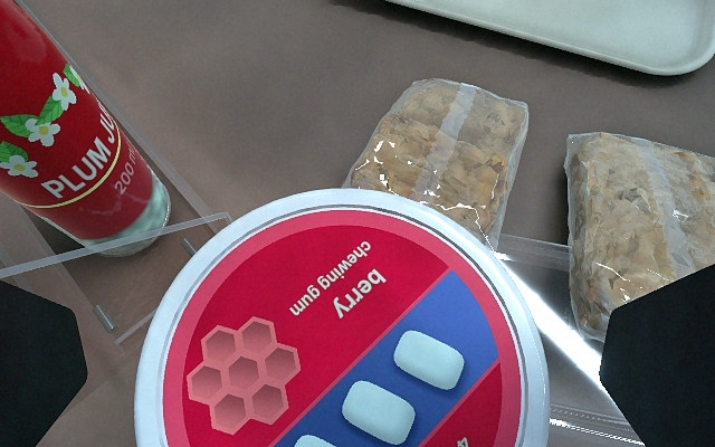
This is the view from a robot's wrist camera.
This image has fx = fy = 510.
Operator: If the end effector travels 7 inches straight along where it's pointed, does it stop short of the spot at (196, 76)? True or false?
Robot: True
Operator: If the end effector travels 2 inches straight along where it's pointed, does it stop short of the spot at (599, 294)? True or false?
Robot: True
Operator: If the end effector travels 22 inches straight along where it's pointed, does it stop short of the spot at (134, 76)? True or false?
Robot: False
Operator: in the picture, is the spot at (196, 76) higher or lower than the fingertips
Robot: Higher
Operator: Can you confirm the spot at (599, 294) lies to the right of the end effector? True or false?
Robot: True
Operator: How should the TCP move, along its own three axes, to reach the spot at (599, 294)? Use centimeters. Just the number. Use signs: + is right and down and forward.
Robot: [9.6, 5.3, 11.3]
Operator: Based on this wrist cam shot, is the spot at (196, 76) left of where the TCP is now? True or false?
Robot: True
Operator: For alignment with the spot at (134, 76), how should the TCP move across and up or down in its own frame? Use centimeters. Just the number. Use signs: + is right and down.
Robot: [-13.1, -1.8]
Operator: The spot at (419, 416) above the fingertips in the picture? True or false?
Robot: False
